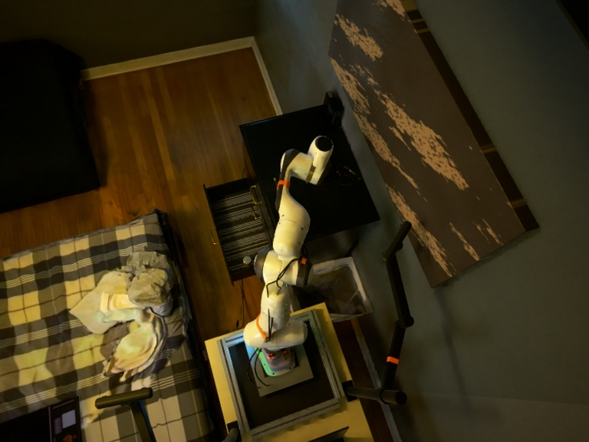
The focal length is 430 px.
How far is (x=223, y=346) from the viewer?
1.997 meters

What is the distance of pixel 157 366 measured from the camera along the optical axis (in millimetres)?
2223

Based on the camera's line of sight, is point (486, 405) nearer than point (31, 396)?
Yes

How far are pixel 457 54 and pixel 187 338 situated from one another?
189.3 centimetres

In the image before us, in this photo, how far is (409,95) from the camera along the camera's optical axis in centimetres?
135.6

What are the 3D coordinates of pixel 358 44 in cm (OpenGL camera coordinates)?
(24.4, 67.0, -162.1)

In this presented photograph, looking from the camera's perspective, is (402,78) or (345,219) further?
(345,219)

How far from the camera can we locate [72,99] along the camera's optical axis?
2.941 metres

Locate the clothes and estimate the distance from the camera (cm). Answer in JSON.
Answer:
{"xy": [143, 288], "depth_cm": 219.7}

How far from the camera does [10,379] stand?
215.3cm

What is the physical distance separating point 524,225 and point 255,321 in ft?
3.383

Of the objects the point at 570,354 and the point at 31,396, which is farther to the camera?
the point at 31,396

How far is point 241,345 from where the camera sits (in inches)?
80.69

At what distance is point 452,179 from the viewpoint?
1.249 metres

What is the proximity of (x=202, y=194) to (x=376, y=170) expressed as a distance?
5.658 ft

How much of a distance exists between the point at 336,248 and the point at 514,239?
1335 mm

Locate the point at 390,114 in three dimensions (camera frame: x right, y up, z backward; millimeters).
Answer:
(344, 379, -1520)

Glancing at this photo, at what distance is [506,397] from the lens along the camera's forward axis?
1367 mm
